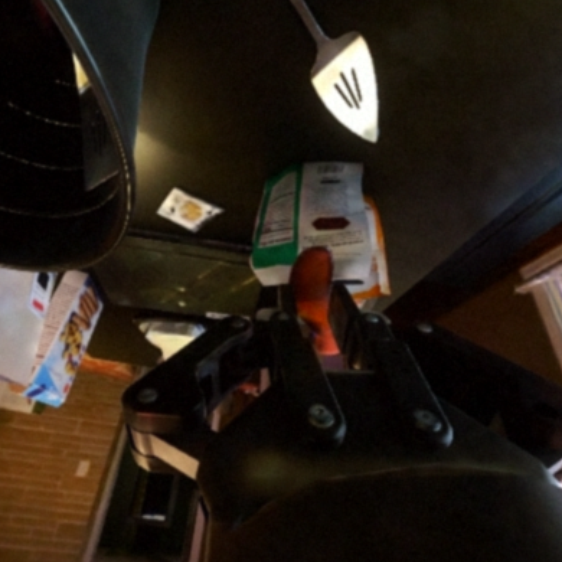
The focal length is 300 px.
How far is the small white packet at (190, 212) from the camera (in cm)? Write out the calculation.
Real size ≈ 8.3 cm
Edge pixels: (164, 200), (208, 220)
Apparent size = √((208 − 164)² + (220 − 200)²) = 48 px
Depth = focal length × real size ÷ apparent size = 300 × 8.3 ÷ 48 = 51.9 cm
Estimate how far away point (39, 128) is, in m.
0.31
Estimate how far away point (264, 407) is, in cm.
8.4
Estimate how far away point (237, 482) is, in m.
0.06
